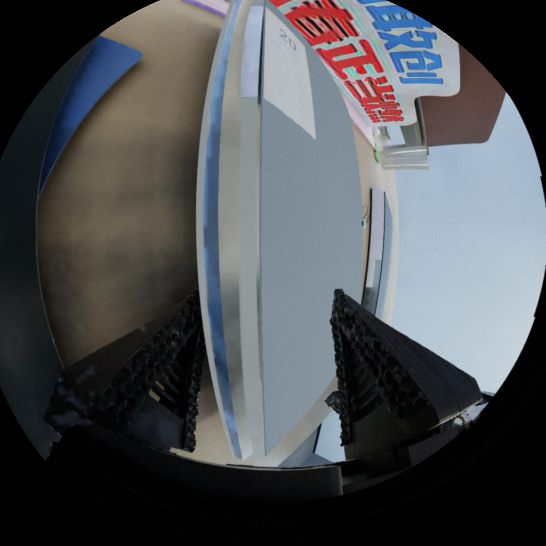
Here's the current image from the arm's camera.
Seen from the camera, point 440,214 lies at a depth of 122.7 cm.
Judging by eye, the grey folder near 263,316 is 7.6 cm from the camera.
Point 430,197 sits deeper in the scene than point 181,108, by 117.4 cm.
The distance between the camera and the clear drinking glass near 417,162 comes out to 34.7 cm.
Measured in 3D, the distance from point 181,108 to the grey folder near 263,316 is 12.2 cm.
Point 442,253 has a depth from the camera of 125.9 cm.
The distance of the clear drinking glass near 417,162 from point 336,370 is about 50.9 cm.
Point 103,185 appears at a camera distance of 6.3 cm.
